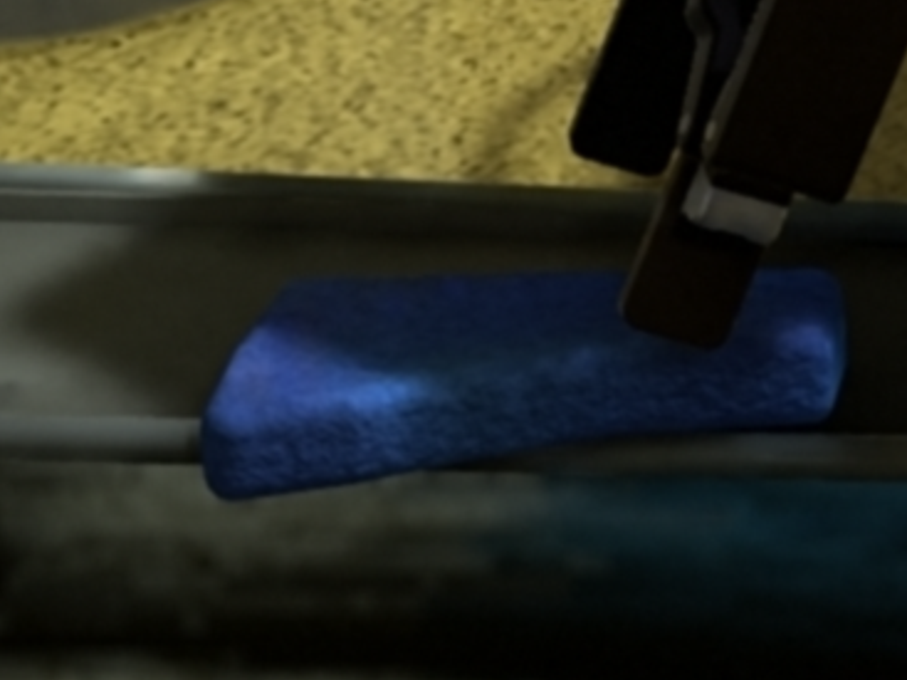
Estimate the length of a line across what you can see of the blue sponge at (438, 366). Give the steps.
Physical span ≈ 13.1 cm
Edges: (210, 398), (844, 311)
Apparent span = √((844 - 210)² + (398 - 311)²) = 640 px
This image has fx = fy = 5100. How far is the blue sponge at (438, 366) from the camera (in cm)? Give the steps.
Distance from the camera = focal length × physical span / apparent span = 5100 × 13.1 / 640 = 104.4 cm
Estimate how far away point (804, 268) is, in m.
1.090
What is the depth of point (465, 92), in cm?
116.8
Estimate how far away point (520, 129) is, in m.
1.153
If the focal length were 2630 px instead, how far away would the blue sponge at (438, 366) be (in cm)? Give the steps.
Distance from the camera = focal length × physical span / apparent span = 2630 × 13.1 / 640 = 53.8 cm
